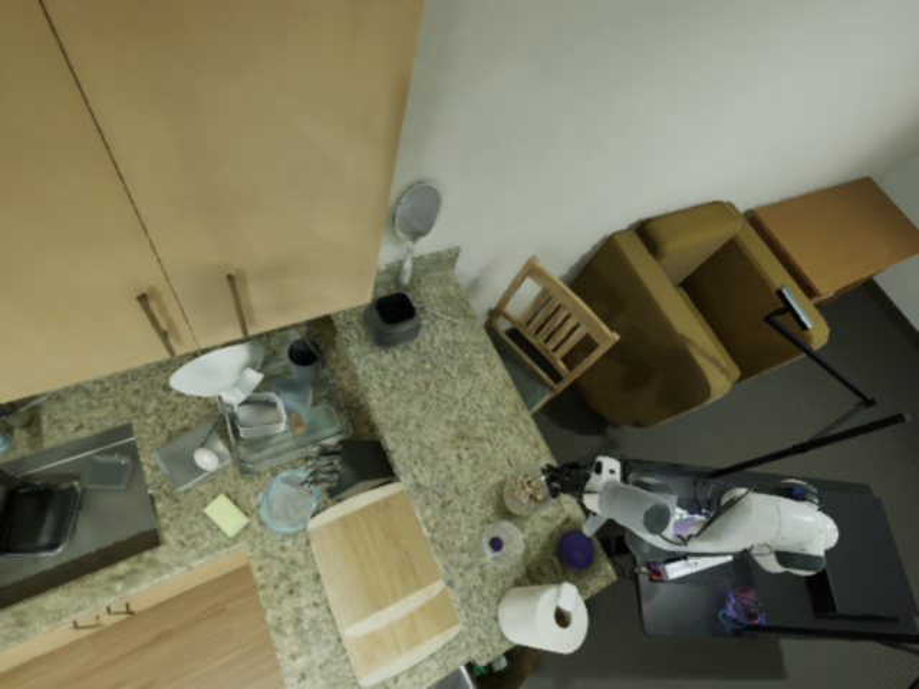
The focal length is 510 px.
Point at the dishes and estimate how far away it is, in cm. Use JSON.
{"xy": [233, 366], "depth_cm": 140.3}
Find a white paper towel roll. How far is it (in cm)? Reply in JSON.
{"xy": [523, 616], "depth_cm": 122.8}
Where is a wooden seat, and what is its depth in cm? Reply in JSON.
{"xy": [534, 381], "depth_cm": 216.9}
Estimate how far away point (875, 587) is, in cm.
190.0
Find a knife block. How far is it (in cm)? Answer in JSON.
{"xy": [364, 457], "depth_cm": 149.4}
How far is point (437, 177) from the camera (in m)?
1.43
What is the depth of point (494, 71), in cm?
118.2
